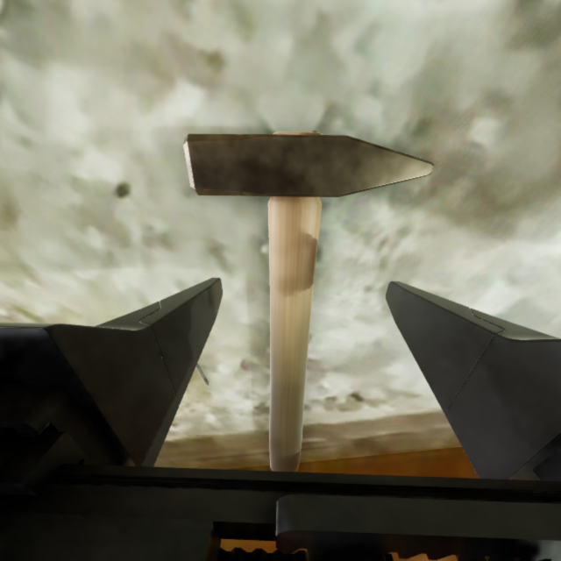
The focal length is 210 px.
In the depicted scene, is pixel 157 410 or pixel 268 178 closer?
pixel 157 410

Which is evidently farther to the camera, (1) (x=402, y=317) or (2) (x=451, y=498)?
(1) (x=402, y=317)

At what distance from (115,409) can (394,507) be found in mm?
59

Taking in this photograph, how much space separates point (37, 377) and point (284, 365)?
0.410 ft

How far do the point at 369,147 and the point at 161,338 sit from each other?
0.345ft

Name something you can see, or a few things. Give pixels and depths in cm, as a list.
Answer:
- hammer (260, 173): 8.9 cm

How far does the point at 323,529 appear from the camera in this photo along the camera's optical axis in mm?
24

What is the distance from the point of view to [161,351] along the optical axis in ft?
0.212

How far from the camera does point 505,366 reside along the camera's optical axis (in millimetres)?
55

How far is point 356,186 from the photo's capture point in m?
0.092

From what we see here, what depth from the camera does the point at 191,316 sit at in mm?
80

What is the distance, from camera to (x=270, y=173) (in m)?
0.089

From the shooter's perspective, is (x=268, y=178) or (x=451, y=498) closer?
(x=451, y=498)

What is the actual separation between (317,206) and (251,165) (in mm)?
36

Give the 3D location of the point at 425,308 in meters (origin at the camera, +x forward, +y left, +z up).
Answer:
(0.081, -0.057, -0.011)

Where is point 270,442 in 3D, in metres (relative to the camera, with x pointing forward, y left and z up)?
(0.204, 0.010, -0.159)

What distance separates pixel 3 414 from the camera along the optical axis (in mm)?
37

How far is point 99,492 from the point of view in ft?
0.118
